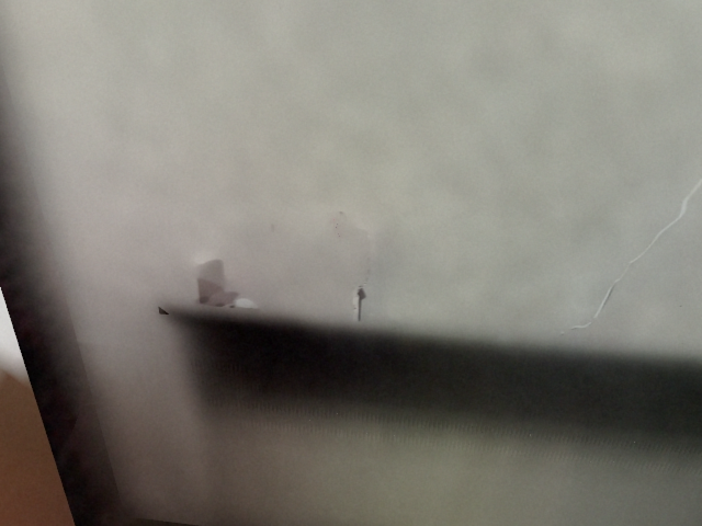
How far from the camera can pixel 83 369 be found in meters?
0.997

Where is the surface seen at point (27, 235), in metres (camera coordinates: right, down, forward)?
(-0.636, -0.055, 0.808)

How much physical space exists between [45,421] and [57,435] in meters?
0.061

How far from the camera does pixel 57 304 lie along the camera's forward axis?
89.8cm

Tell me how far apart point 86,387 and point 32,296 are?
0.981 ft

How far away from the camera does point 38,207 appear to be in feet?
2.719

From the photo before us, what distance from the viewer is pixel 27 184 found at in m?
0.799

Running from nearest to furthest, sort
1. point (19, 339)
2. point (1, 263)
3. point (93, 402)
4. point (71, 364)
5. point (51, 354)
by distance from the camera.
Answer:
point (1, 263), point (19, 339), point (51, 354), point (71, 364), point (93, 402)

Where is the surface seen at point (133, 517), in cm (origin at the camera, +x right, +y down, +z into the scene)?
(-64.9, 76.0, 122.2)

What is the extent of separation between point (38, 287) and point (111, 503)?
697 mm

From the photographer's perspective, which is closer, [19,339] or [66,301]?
[19,339]

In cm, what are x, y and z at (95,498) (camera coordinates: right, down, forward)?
(-67.3, 62.1, 108.3)

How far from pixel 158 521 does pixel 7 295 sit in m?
0.836

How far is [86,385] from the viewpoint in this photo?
1010 millimetres

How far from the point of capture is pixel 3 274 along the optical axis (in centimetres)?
76.4

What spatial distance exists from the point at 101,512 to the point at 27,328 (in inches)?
24.21

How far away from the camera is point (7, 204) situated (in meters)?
0.758

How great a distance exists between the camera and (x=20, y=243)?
2.601 feet

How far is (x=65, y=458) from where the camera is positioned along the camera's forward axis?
0.960 meters

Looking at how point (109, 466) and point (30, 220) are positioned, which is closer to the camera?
point (30, 220)

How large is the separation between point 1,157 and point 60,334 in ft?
1.288

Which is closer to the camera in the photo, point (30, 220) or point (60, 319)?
point (30, 220)

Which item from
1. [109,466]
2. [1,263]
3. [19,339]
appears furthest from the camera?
[109,466]
